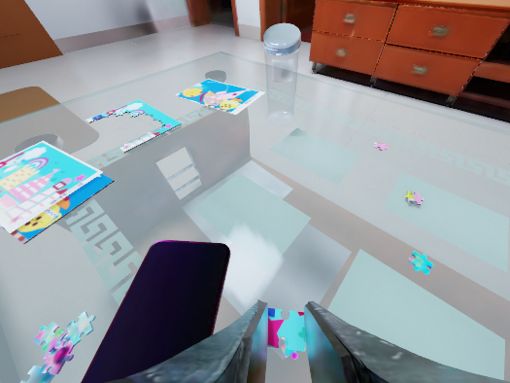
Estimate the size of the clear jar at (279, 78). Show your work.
Physical span ≈ 10.8 cm
Edge pixels: (278, 124), (281, 52)
Span in the image = √((281 − 278)² + (124 − 52)²) = 72 px
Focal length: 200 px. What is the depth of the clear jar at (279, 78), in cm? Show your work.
Distance from the camera = focal length × physical span / span in the image = 200 × 10.8 / 72 = 30.0 cm
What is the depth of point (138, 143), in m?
0.319
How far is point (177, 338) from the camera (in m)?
0.148
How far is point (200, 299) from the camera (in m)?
0.165
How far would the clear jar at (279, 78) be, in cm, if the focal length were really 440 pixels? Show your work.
Distance from the camera = focal length × physical span / span in the image = 440 × 10.8 / 72 = 66.0 cm
